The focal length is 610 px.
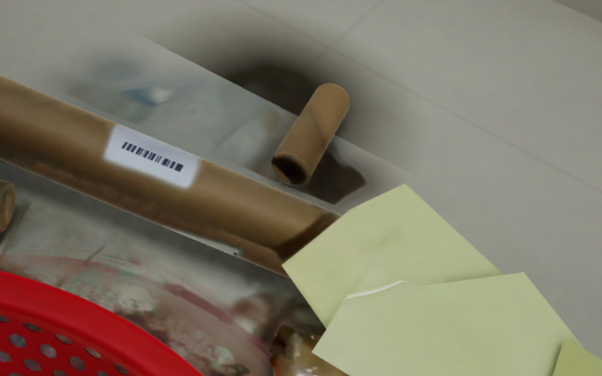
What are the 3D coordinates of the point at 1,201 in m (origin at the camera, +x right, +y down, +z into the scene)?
(-0.279, 0.013, 0.571)

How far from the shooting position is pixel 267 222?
0.560 m

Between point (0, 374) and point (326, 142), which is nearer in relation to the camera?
point (0, 374)

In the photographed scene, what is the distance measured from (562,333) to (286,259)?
0.256 m

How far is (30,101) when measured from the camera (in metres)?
0.574

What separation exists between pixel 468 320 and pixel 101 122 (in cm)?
38.3

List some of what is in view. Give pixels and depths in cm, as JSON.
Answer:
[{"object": "red basket", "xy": [153, 368], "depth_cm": 34.1}]

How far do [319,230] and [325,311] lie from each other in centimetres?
8.0

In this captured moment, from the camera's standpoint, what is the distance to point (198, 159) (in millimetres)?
585

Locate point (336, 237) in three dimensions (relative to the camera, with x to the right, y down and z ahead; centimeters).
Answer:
(3.1, 4.4, 54.1)

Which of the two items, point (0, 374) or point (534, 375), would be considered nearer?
point (0, 374)

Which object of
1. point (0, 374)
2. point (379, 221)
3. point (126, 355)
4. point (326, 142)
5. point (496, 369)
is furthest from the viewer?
point (326, 142)

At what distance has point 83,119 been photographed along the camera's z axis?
57.7cm

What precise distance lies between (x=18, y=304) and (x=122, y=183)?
0.774 feet

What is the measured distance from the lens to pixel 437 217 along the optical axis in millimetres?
582

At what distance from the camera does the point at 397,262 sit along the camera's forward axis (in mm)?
548

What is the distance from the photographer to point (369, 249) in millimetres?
545

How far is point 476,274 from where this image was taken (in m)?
0.569
